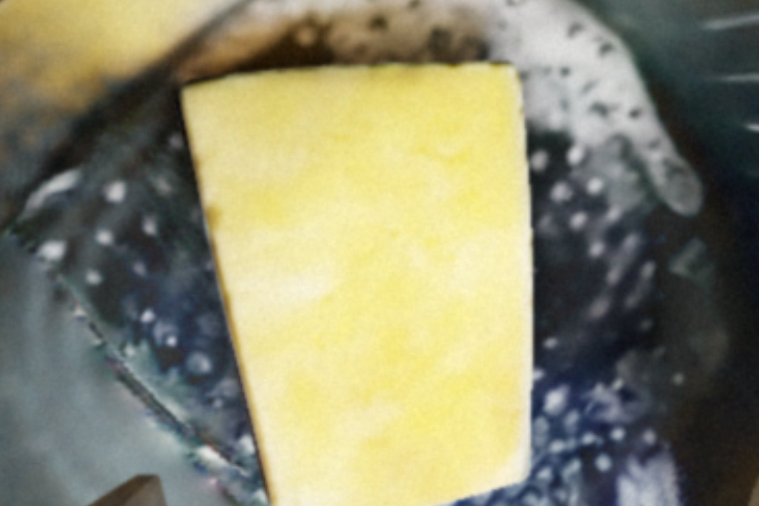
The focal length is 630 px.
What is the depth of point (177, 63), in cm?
13.7
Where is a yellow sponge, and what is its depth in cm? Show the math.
Location: (401, 374)
Opposite edges: (342, 64), (432, 505)
Size in pixels = √((432 - 342)² + (505 - 64)²) = 450 px
Physical size ≈ 11.2 cm
Depth = focal length × physical size / size in pixels = 630 × 11.2 / 450 = 15.7 cm
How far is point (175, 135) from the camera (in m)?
0.149
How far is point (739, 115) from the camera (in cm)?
14.9
